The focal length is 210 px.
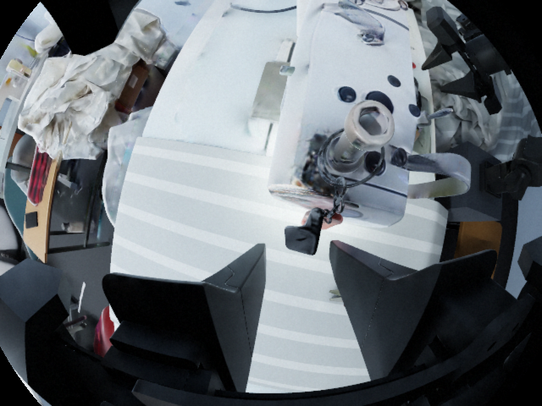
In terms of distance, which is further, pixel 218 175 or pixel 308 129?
pixel 218 175

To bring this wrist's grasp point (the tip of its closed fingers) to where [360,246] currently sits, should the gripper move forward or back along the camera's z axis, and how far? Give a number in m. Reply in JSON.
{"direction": "forward", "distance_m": 0.181}

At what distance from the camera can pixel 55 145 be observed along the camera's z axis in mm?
585

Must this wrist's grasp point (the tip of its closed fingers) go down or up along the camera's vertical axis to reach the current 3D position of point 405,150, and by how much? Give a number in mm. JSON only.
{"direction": "up", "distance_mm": 54}

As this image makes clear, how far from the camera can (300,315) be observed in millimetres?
289

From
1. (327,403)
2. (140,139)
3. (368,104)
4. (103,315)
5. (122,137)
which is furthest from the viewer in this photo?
(103,315)

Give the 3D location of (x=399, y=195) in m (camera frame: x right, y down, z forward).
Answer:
(0.064, -0.004, 0.091)

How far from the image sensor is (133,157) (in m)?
0.34

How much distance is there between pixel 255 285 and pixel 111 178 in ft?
2.09

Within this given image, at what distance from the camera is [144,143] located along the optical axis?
337mm

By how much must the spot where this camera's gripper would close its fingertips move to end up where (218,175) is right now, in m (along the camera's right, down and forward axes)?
(-0.096, -0.068, 0.208)

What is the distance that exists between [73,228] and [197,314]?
160.1 centimetres

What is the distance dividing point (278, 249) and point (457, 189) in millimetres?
244

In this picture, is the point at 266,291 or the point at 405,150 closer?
the point at 405,150

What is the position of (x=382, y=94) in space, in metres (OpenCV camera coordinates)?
(0.061, -0.060, 0.094)

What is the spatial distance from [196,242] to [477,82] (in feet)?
1.70

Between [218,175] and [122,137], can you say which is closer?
[218,175]

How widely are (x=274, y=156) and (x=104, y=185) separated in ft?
2.08

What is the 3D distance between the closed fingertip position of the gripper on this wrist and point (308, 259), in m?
0.20

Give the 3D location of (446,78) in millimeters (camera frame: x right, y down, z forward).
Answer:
(457, -325, 344)

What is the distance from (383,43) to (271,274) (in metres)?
0.30

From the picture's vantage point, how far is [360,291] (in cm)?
7.0

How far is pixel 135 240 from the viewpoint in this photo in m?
0.32

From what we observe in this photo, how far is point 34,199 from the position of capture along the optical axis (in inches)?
23.30

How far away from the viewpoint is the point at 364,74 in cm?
9.7

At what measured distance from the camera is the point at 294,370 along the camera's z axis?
28.0 centimetres

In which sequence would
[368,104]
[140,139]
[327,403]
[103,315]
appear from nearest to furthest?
[327,403], [368,104], [140,139], [103,315]
